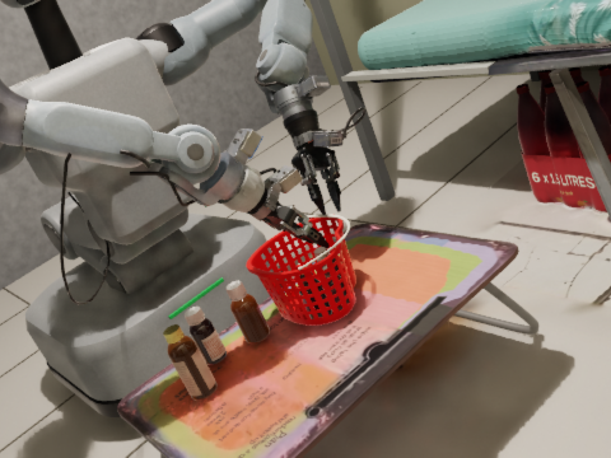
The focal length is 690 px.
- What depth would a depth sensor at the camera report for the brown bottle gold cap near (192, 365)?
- 1.13 metres or so.
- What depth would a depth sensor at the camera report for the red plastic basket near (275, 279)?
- 1.20 metres or so.
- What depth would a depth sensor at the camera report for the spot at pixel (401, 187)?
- 2.28 metres or so.
